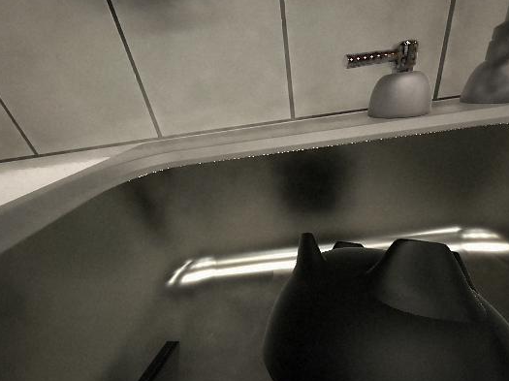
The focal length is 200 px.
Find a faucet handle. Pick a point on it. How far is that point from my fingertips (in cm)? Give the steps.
Where the fingertips would meet: pixel (257, 341), depth ~ 12.3 cm
Faucet handle: pixel (402, 55), depth ~ 18.1 cm
Forward = object depth - fingertip depth = 18.1 - 12.3 = 5.8 cm
Right of the fingertips ~ 12.9 cm
Down from the fingertips ~ -21.5 cm
Total distance = sqrt(forward**2 + right**2 + down**2) = sqrt(5.8**2 + 12.9**2 + (-21.5)**2) = 25.7 cm
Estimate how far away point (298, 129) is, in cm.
20.6
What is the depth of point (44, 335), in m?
0.10
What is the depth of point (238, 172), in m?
0.18
